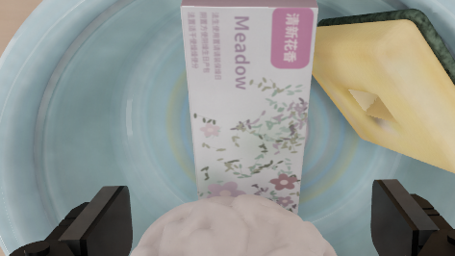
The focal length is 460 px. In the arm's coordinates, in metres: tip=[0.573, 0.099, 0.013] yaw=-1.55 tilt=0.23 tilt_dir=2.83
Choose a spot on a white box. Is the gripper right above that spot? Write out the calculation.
White box: pixel (243, 85)
Spot straight below the gripper: (262, 124)
Error right in the image ≈ -0.008 m
Error up in the image ≈ 0.020 m
Image right, in the arm's axes = (cos(yaw), sin(yaw)) = (cos(-1.55), sin(-1.55)) = (0.021, -1.000)
Image up, in the arm's axes = (-sin(yaw), cos(yaw)) = (1.000, 0.021)
Move = error right × image right + error up × image up = -0.008 × (0.021, -1.000) + 0.020 × (1.000, 0.021) = (0.020, 0.008) m
New position = tip + move = (0.573, 0.099) + (0.020, 0.008) = (0.593, 0.107) m
Distance to move = √(0.020² + 0.008²) = 0.022 m
Lined up (within 0.02 m)? 0.022 ≥ 0.02, so no
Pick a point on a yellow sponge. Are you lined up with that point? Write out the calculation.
Yellow sponge: pixel (359, 53)
Spot straight below the gripper: (262, 124)
Error right in the image ≈ 0.037 m
Error up in the image ≈ 0.039 m
Image right, in the arm's axes = (cos(yaw), sin(yaw)) = (cos(-1.55), sin(-1.55)) = (0.021, -1.000)
Image up, in the arm's axes = (-sin(yaw), cos(yaw)) = (1.000, 0.021)
Move = error right × image right + error up × image up = 0.037 × (0.021, -1.000) + 0.039 × (1.000, 0.021) = (0.040, -0.036) m
New position = tip + move = (0.573, 0.099) + (0.040, -0.036) = (0.613, 0.063) m
Distance to move = √(0.040² + (-0.036)²) = 0.054 m
Lined up (within 0.02 m)? 0.054 ≥ 0.02, so no
